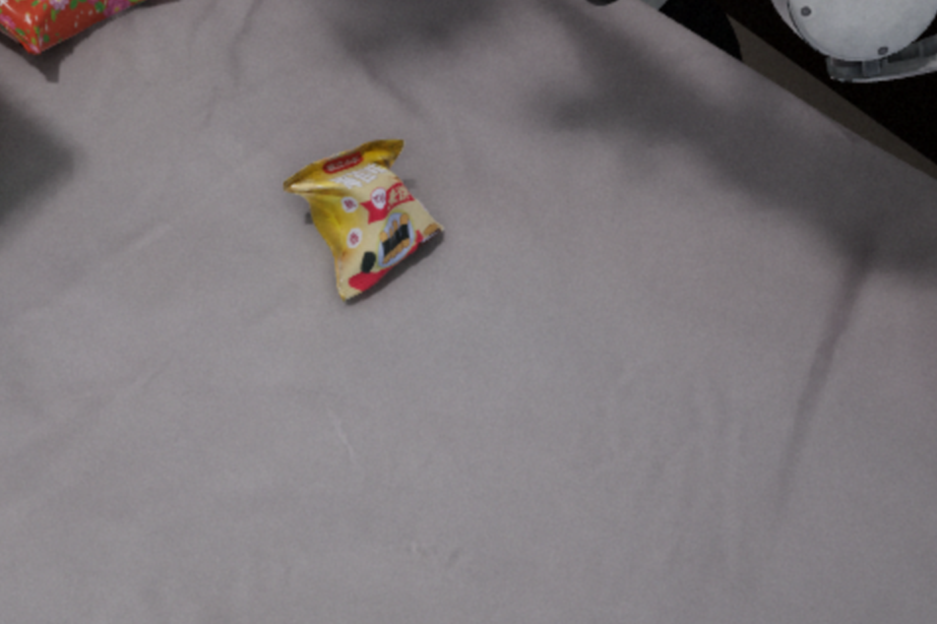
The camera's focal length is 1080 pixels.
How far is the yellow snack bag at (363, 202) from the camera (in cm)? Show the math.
True size ≈ 7.4 cm
Endpoints: (338, 153), (396, 263)
Apparent size = √((396 − 338)² + (263 − 153)²) = 124 px
Distance = focal length × true size / apparent size = 1080 × 7.4 / 124 = 64.5 cm
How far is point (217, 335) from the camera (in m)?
0.617
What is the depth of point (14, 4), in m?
0.654
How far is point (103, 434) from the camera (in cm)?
57.1
